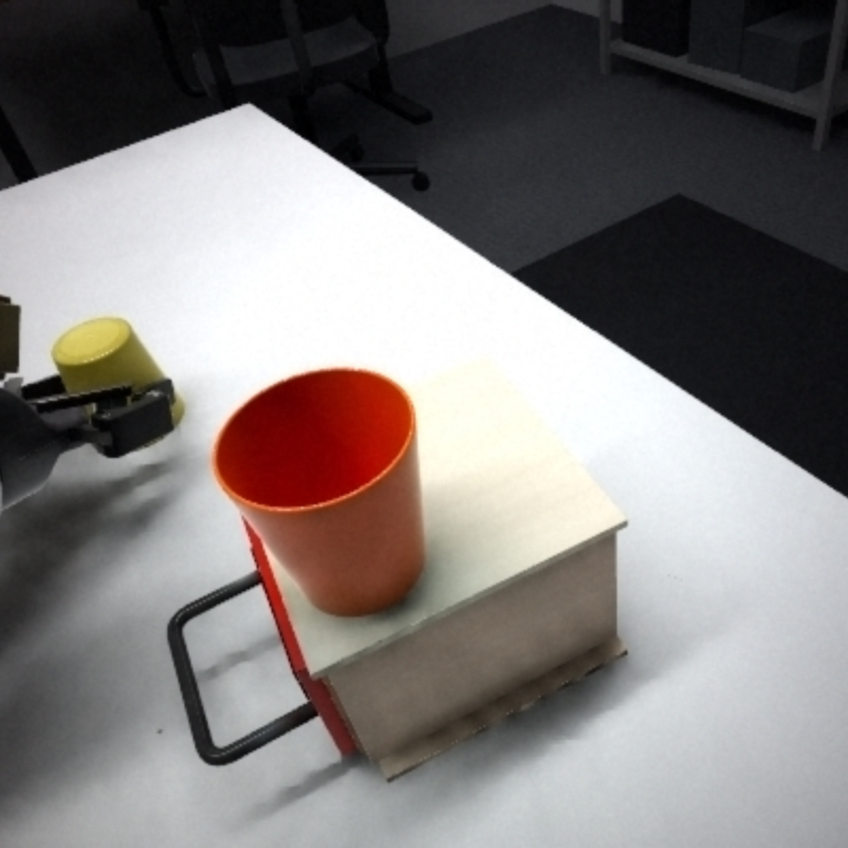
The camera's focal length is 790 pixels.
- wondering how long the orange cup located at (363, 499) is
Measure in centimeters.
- Around 10.1 cm.
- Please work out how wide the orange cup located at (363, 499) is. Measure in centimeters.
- Around 7.0 cm.
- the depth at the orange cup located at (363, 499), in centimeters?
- Around 27.4 cm.
